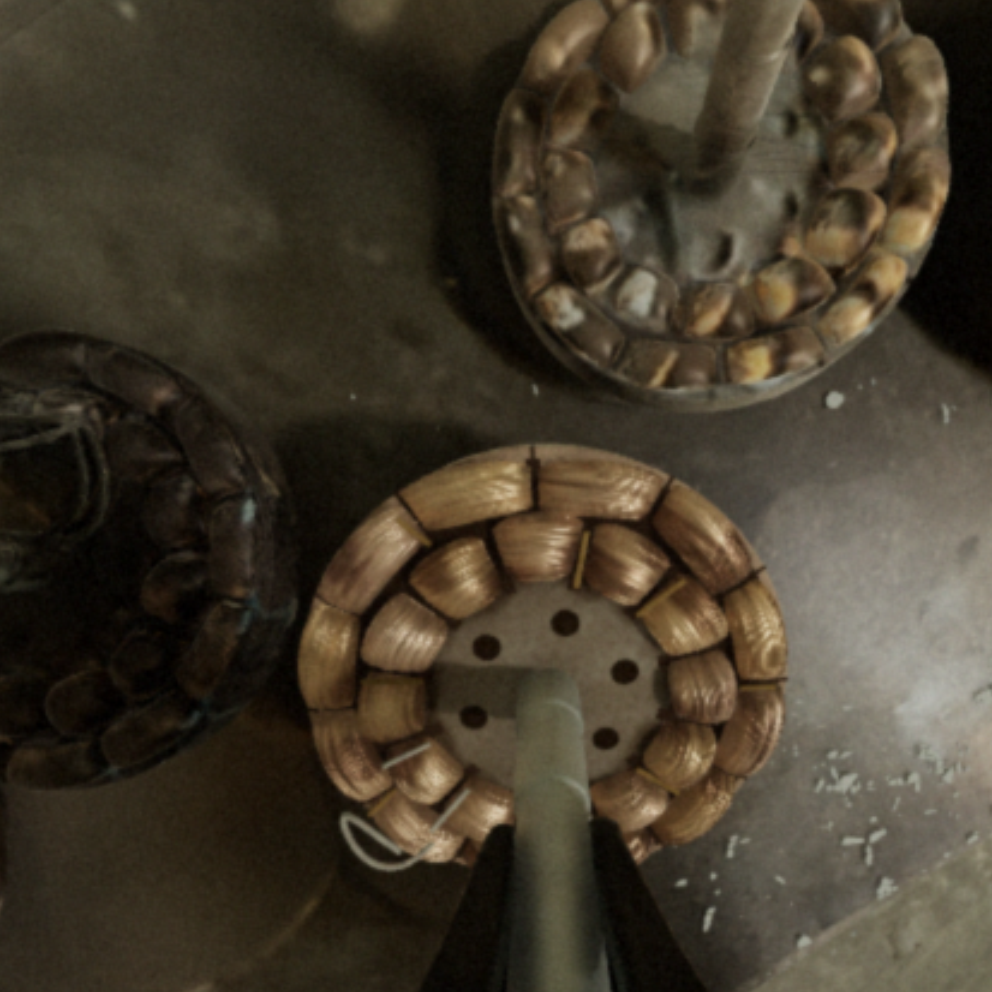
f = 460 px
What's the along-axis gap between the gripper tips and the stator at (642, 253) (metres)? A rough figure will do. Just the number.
0.12
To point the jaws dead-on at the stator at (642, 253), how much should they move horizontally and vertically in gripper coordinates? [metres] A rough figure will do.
right: 0.03, up: 0.12
